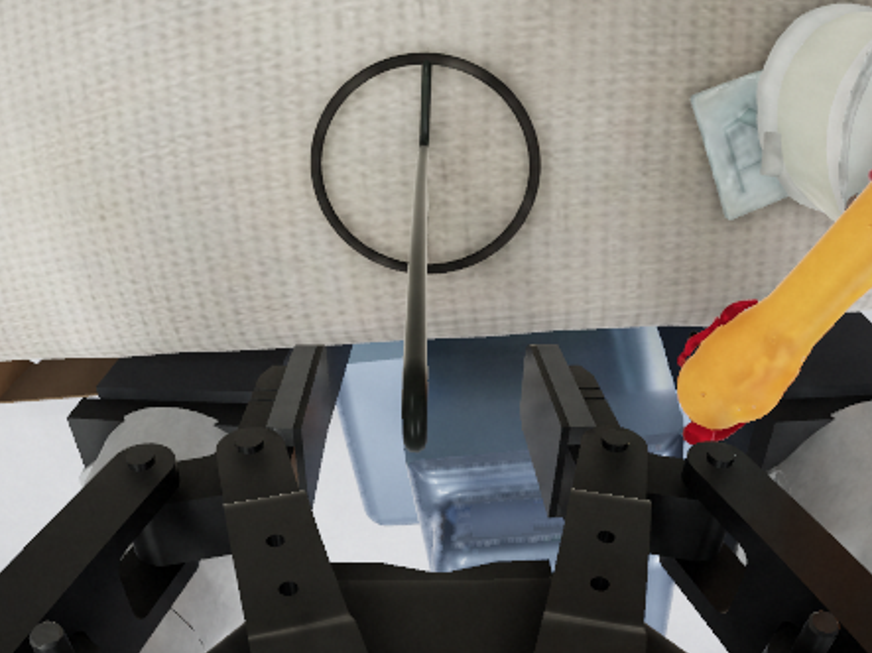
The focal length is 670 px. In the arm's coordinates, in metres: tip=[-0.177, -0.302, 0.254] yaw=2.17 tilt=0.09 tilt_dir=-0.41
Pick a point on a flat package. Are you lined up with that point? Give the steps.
Flat package: at (731, 111)
Where the gripper would land: (446, 152)
Gap right in the picture: about 0.159 m
Gap up in the picture: about 0.036 m
Picture right, in the arm's axes = (cos(yaw), sin(yaw)) = (cos(2.17), sin(2.17)) = (-0.564, 0.826)
Picture up, in the arm's axes = (-sin(yaw), cos(yaw)) = (-0.826, -0.564)
Move = gap right * picture right + gap up * picture up = 0.159 * (-0.564, 0.826) + 0.036 * (-0.826, -0.564) = (-0.119, 0.111) m
Target = tip + move = (-0.177, -0.302) + (-0.119, 0.111) = (-0.296, -0.191) m
Length of the move = sqrt((-0.119)^2 + 0.111^2) = 0.163 m
Lined up (within 0.02 m)? 0.163 >= 0.02, so no
